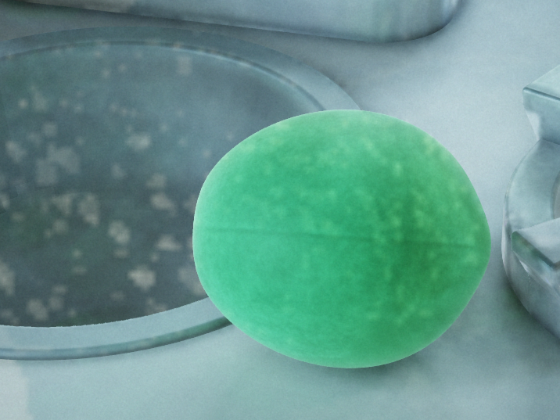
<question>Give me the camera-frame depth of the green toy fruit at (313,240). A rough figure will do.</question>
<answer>Somewhere near 52 cm.</answer>
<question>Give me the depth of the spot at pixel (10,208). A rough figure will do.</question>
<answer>Somewhere near 70 cm.</answer>
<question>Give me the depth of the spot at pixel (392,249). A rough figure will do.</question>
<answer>Somewhere near 52 cm.</answer>
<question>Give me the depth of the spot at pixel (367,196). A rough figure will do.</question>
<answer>Somewhere near 52 cm.</answer>
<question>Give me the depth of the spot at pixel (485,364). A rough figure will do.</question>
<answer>Somewhere near 56 cm.</answer>
